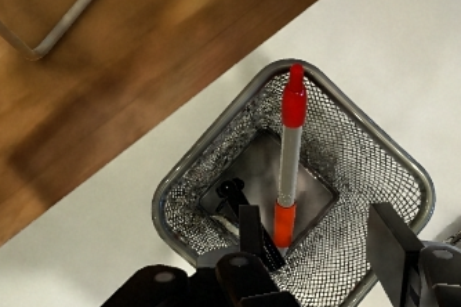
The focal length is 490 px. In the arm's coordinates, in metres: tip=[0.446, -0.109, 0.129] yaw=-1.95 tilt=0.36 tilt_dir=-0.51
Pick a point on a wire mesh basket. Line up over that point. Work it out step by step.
Wire mesh basket: pixel (262, 183)
Going straight down, the gripper lands at: (265, 211)
Offset right in the picture ≈ -0.001 m
Offset up in the picture ≈ 0.018 m
Picture right, in the arm's axes = (cos(yaw), sin(yaw)) = (cos(-1.95), sin(-1.95)) = (-0.370, -0.929)
Picture up, in the arm's axes = (-sin(yaw), cos(yaw)) = (0.929, -0.370)
Move = offset right · picture right + offset up · picture up = -0.001 · (-0.370, -0.929) + 0.018 · (0.929, -0.370) = (0.017, -0.006) m
New position = tip + move = (0.446, -0.109) + (0.017, -0.006) = (0.463, -0.115) m
Length of the move = √(0.017² + (-0.006)²) = 0.018 m
Lined up before the move (within 0.02 m)? 0.018 < 0.02, so yes
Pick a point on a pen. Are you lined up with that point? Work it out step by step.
Pen: pixel (282, 235)
Going straight down, the gripper lands at: (265, 211)
Offset right in the picture ≈ 0.007 m
Offset up in the picture ≈ -0.013 m
Picture right, in the arm's axes = (cos(yaw), sin(yaw)) = (cos(-1.95), sin(-1.95)) = (-0.370, -0.929)
Picture up, in the arm's axes = (-sin(yaw), cos(yaw)) = (0.929, -0.370)
Move = offset right · picture right + offset up · picture up = 0.007 · (-0.370, -0.929) + (-0.013) · (0.929, -0.370) = (-0.015, -0.002) m
New position = tip + move = (0.446, -0.109) + (-0.015, -0.002) = (0.431, -0.111) m
Length of the move = √((-0.015)² + (-0.002)²) = 0.015 m
Lined up (within 0.02 m)? 0.015 < 0.02, so yes
